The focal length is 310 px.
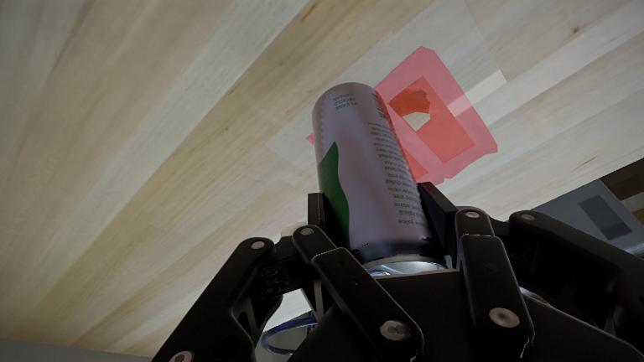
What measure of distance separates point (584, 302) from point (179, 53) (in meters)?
0.262

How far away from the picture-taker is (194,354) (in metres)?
0.073

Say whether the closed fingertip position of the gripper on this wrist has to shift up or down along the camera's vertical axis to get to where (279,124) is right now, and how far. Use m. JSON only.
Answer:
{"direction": "up", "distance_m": 0.062}

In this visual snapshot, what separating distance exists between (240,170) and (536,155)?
319mm

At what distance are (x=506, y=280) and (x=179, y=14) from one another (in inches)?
9.27

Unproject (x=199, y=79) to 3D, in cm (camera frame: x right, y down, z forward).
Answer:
(-9.6, -7.9, 24.2)

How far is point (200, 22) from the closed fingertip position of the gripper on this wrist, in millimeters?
167

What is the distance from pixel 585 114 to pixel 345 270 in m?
0.340

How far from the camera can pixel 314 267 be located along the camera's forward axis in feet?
0.321

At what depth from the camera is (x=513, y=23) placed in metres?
0.231

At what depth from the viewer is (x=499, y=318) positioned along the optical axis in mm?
69

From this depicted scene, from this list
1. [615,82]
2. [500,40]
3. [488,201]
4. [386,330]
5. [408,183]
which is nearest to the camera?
[386,330]

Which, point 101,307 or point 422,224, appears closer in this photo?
point 422,224

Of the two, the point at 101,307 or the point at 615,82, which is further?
the point at 101,307

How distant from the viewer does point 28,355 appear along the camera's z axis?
23.57 inches

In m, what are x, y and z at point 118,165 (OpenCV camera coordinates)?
(-0.196, -0.015, 0.298)

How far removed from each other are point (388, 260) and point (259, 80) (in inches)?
7.35

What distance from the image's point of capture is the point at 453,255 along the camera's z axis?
12.9 cm

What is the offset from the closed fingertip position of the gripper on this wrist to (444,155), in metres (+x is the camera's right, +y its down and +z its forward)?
(0.103, -0.038, 0.156)

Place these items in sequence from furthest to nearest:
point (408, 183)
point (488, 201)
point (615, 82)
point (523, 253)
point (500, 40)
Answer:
point (488, 201), point (615, 82), point (500, 40), point (408, 183), point (523, 253)

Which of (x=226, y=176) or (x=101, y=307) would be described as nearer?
(x=226, y=176)

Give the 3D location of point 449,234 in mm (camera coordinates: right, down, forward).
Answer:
(54, 22, 130)

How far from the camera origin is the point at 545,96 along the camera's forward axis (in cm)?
28.2

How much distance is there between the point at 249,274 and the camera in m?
0.099

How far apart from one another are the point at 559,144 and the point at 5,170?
0.552 metres

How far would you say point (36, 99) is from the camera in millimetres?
242

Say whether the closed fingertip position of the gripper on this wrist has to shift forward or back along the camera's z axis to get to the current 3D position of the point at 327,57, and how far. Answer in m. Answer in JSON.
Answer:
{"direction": "forward", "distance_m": 0.068}
